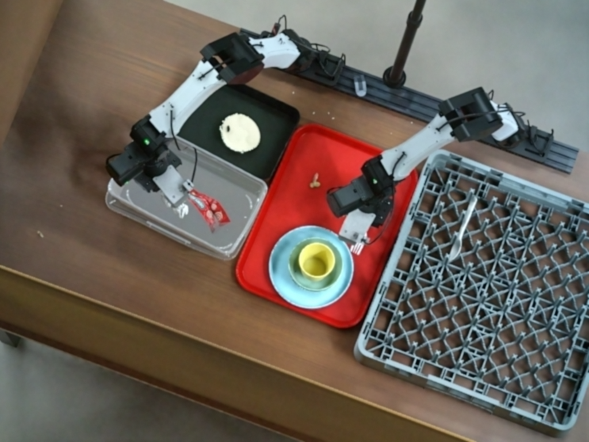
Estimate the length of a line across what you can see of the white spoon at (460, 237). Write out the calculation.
Physical size ≈ 15.5 cm
Opposite edges: (452, 260), (475, 197)
Size in pixels = √((475 - 452)² + (260 - 197)²) = 67 px
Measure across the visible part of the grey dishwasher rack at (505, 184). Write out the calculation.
Physical size ≈ 51.6 cm
Opposite edges: (459, 398), (539, 185)
Size in pixels = √((539 - 459)² + (398 - 185)²) = 228 px
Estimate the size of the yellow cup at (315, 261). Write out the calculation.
Physical size ≈ 8.2 cm
Opposite edges: (302, 274), (329, 248)
Size in pixels = √((329 - 302)² + (274 - 248)²) = 37 px
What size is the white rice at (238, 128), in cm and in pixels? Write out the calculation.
Physical size ≈ 8.8 cm
Opposite edges: (233, 115), (246, 150)
Size in pixels = √((246 - 233)² + (150 - 115)²) = 37 px
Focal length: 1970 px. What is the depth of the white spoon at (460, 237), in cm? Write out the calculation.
Distance from the camera = focal length × physical size / size in pixels = 1970 × 15.5 / 67 = 455.7 cm
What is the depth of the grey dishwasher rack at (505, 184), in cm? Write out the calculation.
Distance from the camera = focal length × physical size / size in pixels = 1970 × 51.6 / 228 = 445.8 cm
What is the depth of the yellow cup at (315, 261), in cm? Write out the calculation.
Distance from the camera = focal length × physical size / size in pixels = 1970 × 8.2 / 37 = 436.6 cm
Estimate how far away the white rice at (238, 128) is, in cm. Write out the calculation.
Distance from the camera = focal length × physical size / size in pixels = 1970 × 8.8 / 37 = 468.5 cm
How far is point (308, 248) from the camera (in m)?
4.28
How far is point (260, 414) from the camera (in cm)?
420.8
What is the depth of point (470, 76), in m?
5.28
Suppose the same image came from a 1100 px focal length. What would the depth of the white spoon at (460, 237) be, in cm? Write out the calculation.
Distance from the camera = focal length × physical size / size in pixels = 1100 × 15.5 / 67 = 254.5 cm
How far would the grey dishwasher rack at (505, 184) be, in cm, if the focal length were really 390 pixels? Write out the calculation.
Distance from the camera = focal length × physical size / size in pixels = 390 × 51.6 / 228 = 88.3 cm
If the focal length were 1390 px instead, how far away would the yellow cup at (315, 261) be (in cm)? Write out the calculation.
Distance from the camera = focal length × physical size / size in pixels = 1390 × 8.2 / 37 = 308.1 cm
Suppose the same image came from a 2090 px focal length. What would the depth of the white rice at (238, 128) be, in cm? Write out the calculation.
Distance from the camera = focal length × physical size / size in pixels = 2090 × 8.8 / 37 = 497.1 cm
